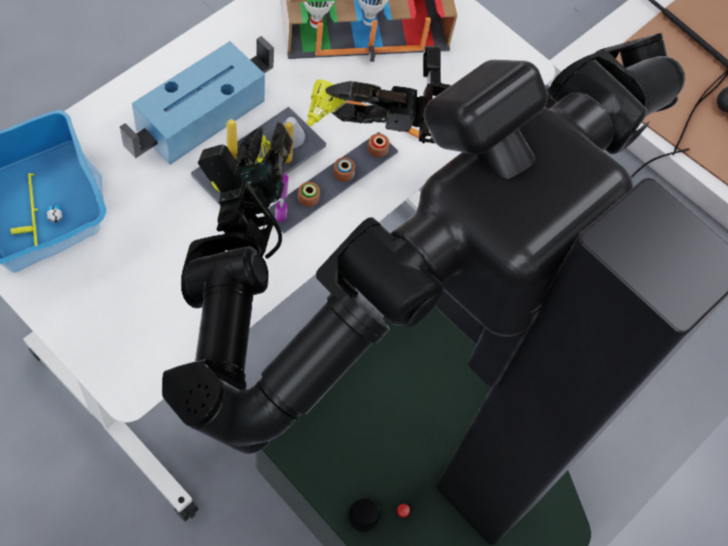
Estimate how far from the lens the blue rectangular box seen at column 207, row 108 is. roughly 6.7 ft
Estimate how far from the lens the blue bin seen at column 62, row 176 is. roughly 6.6 ft
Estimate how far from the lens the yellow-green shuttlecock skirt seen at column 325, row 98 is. roughly 6.2 ft
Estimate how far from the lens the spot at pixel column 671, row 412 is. roughly 9.1 ft
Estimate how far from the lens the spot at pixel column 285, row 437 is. roughly 7.6 ft
